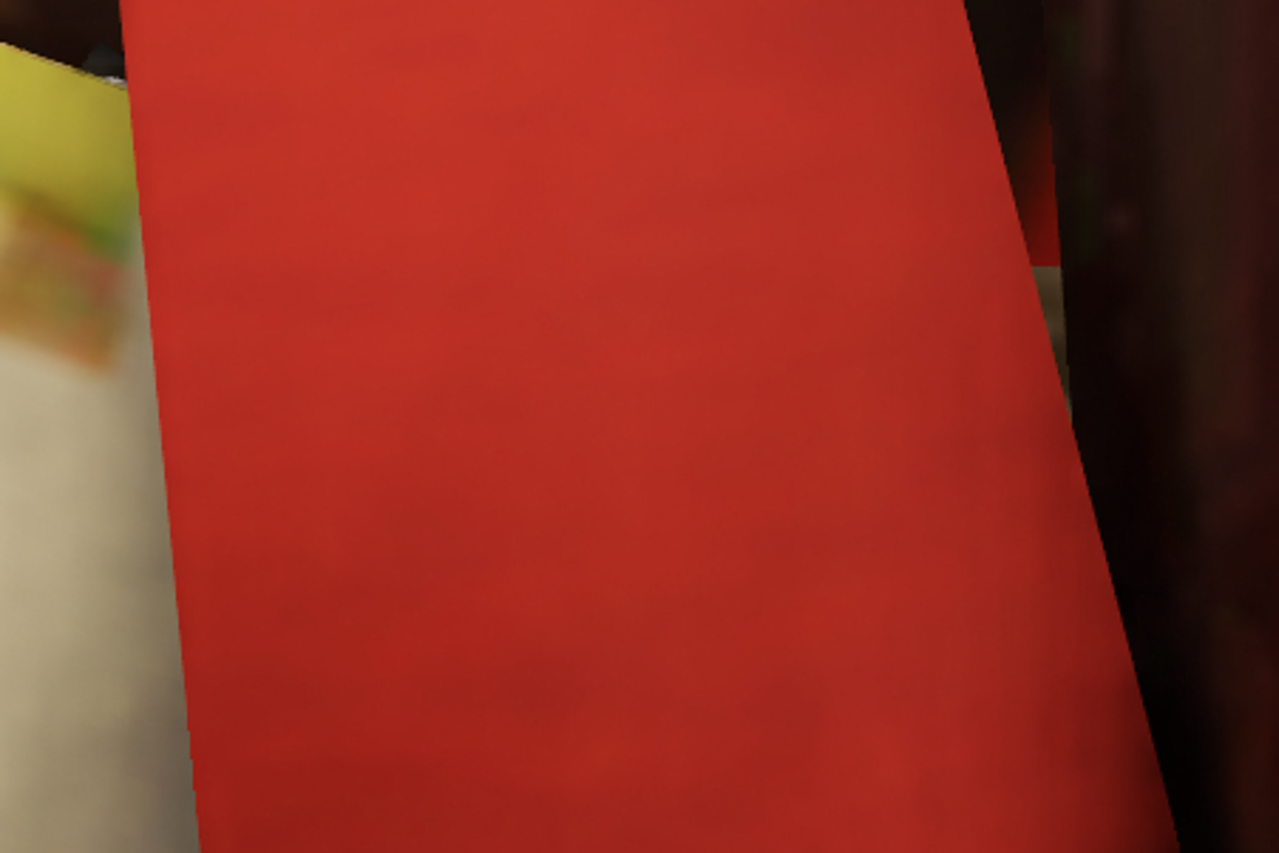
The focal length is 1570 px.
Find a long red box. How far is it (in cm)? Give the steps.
Location: (803, 599)
Endpoints: (173, 562), (1083, 476)
Span in pixels = sqrt((1083 - 173)^2 + (562 - 476)^2) = 914 px
Physical span: about 5.2 cm
Depth = focal length * physical span / span in pixels = 1570 * 5.2 / 914 = 8.9 cm
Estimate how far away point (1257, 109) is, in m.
0.082
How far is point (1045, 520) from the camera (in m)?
0.090
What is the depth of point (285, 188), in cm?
9.4
